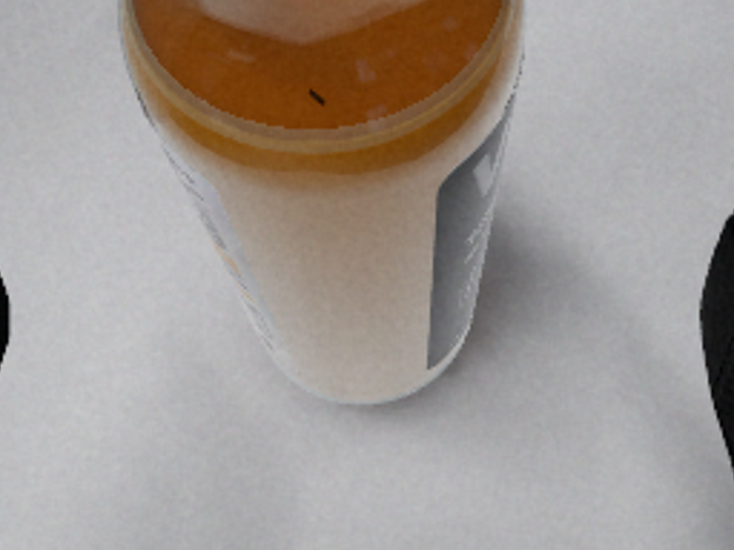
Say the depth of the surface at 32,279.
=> 257 millimeters
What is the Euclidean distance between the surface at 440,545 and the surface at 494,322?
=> 52 millimeters
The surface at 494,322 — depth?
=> 248 millimeters
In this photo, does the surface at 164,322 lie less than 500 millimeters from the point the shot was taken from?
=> yes
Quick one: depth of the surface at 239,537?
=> 236 millimeters
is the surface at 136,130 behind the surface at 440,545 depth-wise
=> yes
